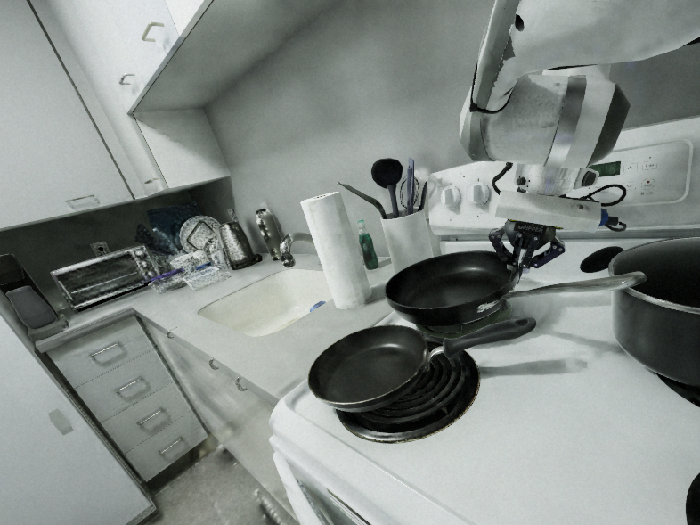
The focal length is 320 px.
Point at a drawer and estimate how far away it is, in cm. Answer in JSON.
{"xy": [166, 406], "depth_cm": 154.9}
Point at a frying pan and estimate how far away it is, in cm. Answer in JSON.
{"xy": [418, 285], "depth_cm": 74.9}
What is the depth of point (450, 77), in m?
0.751
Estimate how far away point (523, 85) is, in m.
0.354
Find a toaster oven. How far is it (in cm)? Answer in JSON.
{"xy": [107, 274], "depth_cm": 156.4}
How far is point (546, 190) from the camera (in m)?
0.467
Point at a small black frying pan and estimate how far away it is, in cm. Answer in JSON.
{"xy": [367, 378], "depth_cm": 52.9}
